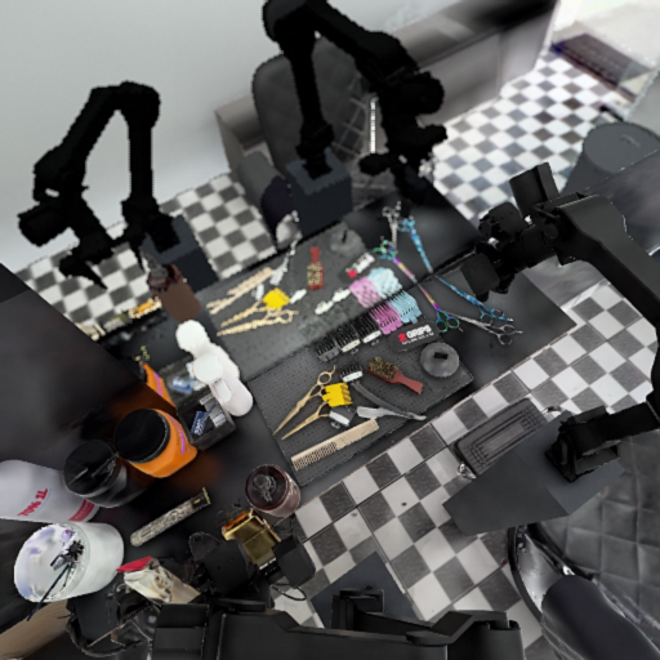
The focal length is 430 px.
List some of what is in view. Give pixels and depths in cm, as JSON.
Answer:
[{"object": "silver engraved trimmer", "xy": [169, 517], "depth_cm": 80.4}, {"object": "black rubber mat", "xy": [282, 395], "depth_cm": 91.6}, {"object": "yellow clipper guard", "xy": [333, 389], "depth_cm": 89.2}, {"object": "small clipper guard", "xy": [339, 414], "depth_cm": 87.3}]

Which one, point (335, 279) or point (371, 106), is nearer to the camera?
point (371, 106)

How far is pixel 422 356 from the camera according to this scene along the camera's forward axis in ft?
2.984

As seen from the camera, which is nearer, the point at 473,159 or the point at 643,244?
the point at 473,159

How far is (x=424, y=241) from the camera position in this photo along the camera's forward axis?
88.4 centimetres

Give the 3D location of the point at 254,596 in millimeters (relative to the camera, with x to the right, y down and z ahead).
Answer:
(-95, 336, 546)

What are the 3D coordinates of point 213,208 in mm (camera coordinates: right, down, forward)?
(-145, -152, 540)

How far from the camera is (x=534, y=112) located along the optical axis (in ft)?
2.435

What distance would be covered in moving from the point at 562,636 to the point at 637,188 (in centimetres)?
127.1

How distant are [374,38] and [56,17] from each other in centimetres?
31.0

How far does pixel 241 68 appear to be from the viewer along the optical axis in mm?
429

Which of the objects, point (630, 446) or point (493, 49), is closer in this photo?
point (493, 49)

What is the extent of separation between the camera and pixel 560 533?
47.13 inches

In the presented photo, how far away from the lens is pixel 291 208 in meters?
0.612

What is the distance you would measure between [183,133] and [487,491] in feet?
3.491

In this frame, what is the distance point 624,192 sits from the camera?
130.4 centimetres

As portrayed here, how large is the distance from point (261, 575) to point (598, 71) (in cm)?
98.0

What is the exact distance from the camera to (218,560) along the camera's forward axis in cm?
57.9
